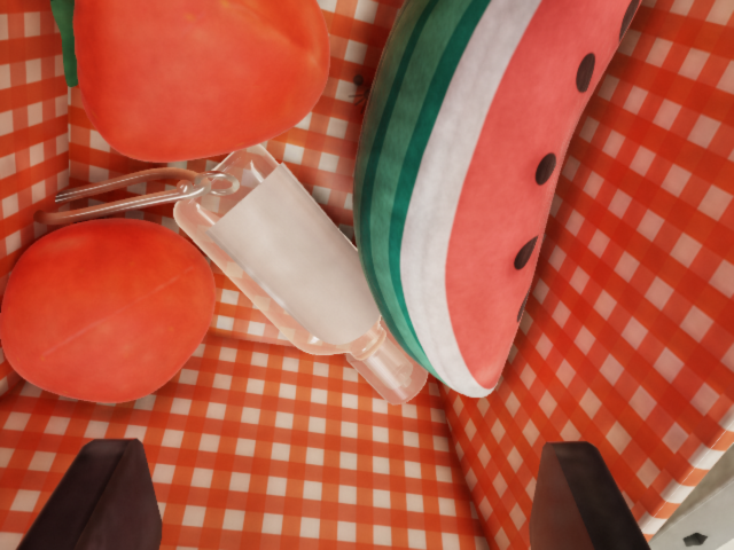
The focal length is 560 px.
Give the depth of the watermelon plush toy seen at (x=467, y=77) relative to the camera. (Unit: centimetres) about 10.7 cm
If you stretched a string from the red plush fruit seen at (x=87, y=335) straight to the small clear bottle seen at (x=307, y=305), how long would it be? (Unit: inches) about 2.3 in
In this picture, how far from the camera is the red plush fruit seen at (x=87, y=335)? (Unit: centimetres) about 13.4 cm
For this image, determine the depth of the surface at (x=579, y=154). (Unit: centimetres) about 14.3 cm
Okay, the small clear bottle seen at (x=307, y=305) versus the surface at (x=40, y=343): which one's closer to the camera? the surface at (x=40, y=343)
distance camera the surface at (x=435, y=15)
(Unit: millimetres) about 109 mm
